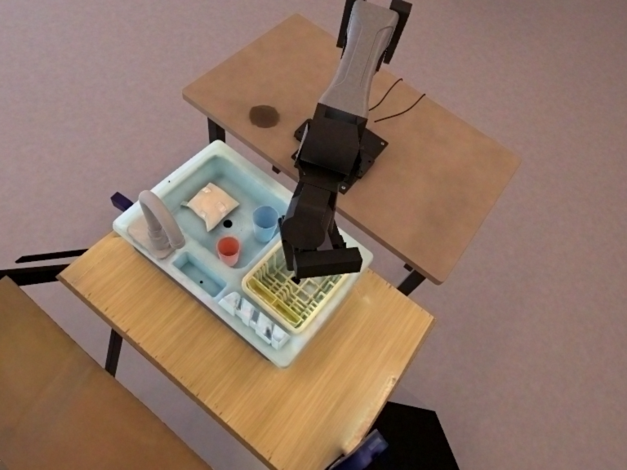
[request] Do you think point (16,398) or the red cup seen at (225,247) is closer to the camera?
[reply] Looks like point (16,398).
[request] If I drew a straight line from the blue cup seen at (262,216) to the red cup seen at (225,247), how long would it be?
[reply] My estimate is 0.090 metres.
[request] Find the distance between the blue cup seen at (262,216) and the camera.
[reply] The depth is 0.803 metres.
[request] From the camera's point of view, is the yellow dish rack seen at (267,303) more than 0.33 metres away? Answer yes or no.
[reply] Yes
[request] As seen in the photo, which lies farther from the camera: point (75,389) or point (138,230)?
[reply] It's point (138,230).
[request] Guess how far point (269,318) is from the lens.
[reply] 0.682 metres or so.
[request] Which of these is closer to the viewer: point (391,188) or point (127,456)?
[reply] Closer: point (127,456)
